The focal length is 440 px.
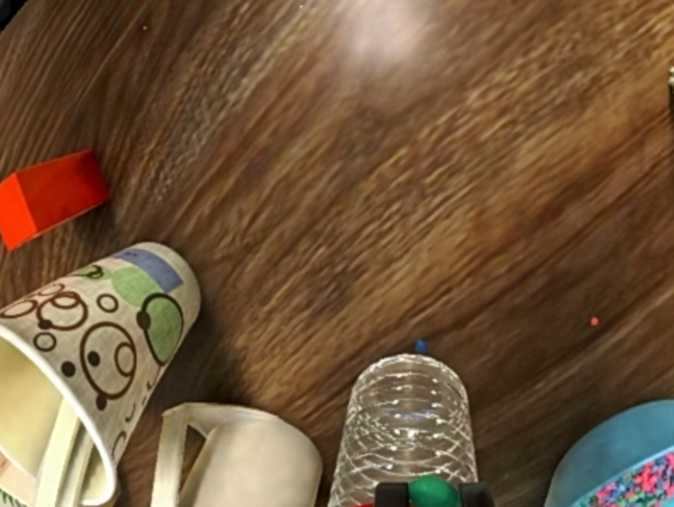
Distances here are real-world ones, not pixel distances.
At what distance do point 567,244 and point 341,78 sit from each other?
5.06 inches

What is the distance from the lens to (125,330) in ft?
0.520

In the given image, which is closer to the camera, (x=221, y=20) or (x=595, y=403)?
(x=221, y=20)

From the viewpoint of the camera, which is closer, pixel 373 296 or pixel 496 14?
pixel 496 14

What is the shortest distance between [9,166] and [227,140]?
0.164 m

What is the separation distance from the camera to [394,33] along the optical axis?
16.8cm

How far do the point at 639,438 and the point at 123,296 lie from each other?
0.820 feet

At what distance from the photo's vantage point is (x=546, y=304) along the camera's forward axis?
0.197 meters

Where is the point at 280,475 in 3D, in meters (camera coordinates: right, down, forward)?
(-0.034, 0.119, 0.216)

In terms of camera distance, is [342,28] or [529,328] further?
[529,328]

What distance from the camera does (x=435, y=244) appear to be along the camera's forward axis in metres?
0.197

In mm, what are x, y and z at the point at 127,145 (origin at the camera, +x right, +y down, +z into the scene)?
(-110, -57, 207)

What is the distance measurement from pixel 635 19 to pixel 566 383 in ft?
0.636

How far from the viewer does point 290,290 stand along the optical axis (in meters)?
0.219

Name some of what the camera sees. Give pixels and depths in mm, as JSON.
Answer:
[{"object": "red orange block", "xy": [78, 175], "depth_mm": 195}, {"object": "patterned cup", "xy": [94, 310], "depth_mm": 151}]

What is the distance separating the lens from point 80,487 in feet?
0.467

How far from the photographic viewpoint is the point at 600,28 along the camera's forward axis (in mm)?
148

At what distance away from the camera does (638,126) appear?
0.159m
